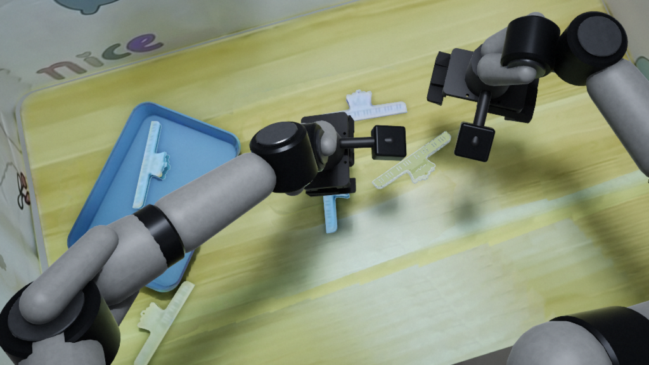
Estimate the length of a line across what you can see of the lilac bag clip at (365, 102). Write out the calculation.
True size ≈ 4.5 cm
Endpoints: (364, 91), (368, 118)
Size in the image = √((368 - 364)² + (118 - 91)²) = 27 px
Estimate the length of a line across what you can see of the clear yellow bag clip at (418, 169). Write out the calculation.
True size ≈ 4.7 cm
Endpoints: (409, 155), (425, 180)
Size in the image = √((425 - 409)² + (180 - 155)²) = 30 px
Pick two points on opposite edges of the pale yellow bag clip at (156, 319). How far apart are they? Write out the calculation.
True size ≈ 4.8 cm
Endpoints: (142, 311), (169, 327)
Size in the image = √((169 - 142)² + (327 - 311)²) = 31 px
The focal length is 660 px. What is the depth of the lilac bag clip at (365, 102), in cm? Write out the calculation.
Depth = focal length × true size / size in the image = 660 × 4.5 / 27 = 110.0 cm
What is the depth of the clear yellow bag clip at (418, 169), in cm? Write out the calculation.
Depth = focal length × true size / size in the image = 660 × 4.7 / 30 = 103.4 cm
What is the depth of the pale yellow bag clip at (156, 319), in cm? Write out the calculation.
Depth = focal length × true size / size in the image = 660 × 4.8 / 31 = 102.2 cm
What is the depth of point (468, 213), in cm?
102.6
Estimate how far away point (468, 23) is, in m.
1.109
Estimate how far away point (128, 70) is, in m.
1.105
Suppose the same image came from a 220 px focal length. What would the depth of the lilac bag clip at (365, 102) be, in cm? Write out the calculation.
Depth = focal length × true size / size in the image = 220 × 4.5 / 27 = 36.7 cm
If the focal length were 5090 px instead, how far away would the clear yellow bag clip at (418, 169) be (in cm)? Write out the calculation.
Depth = focal length × true size / size in the image = 5090 × 4.7 / 30 = 797.4 cm
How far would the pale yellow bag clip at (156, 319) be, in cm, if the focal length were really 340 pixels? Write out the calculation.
Depth = focal length × true size / size in the image = 340 × 4.8 / 31 = 52.6 cm
